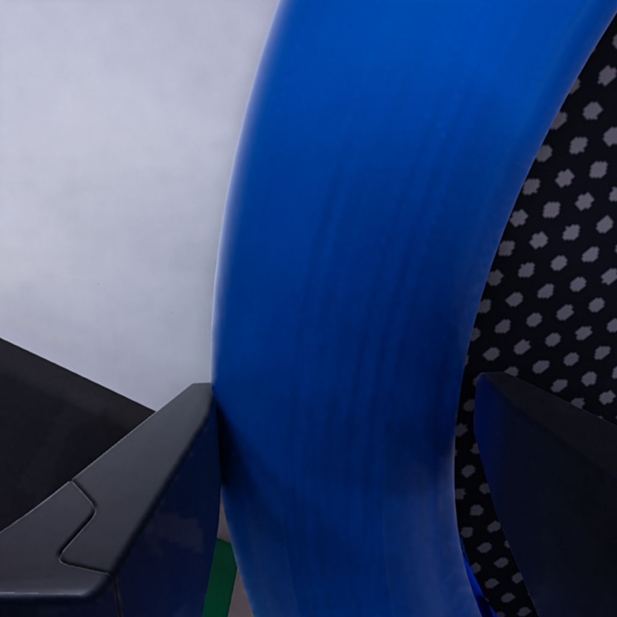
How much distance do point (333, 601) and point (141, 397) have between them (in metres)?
0.07

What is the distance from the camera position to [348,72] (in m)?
0.08

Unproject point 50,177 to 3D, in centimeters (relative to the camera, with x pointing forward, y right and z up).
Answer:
(13.8, -4.9, 2.5)

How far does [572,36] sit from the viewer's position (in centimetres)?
7.6

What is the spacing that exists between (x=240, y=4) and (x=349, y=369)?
0.07 metres

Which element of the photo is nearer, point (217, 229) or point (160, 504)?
point (160, 504)

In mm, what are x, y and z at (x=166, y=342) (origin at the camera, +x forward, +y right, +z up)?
(152, -30, -7)

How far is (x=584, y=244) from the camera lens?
0.12 m

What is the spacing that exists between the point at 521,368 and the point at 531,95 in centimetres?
6.7

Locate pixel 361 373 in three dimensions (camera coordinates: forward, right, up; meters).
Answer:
(0.088, 0.006, -0.008)

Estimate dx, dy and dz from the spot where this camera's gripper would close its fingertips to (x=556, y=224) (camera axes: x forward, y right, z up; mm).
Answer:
(11, 38, 30)

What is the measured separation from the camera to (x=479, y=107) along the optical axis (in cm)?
7.6

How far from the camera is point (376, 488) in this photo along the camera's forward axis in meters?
0.10

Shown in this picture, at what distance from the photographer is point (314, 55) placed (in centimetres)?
7.8

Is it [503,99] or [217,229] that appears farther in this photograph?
[217,229]

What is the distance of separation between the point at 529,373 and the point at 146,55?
90 mm

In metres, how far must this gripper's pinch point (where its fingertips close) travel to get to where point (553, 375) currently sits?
0.05

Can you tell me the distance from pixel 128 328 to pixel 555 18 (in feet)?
0.34

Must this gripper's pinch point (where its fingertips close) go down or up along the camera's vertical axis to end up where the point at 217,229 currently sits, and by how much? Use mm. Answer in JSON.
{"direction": "up", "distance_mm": 31}

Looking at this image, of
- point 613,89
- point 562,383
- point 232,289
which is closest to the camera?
point 232,289

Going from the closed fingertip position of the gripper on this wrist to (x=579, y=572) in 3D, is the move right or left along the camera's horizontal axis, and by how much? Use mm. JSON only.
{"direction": "right", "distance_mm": 26}

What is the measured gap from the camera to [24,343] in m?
0.15

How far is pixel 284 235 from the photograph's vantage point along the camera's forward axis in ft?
0.28

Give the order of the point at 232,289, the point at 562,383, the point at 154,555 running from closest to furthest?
the point at 154,555
the point at 232,289
the point at 562,383

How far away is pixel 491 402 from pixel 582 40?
0.162 feet

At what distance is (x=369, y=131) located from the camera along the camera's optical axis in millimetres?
77

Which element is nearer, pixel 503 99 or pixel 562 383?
pixel 503 99
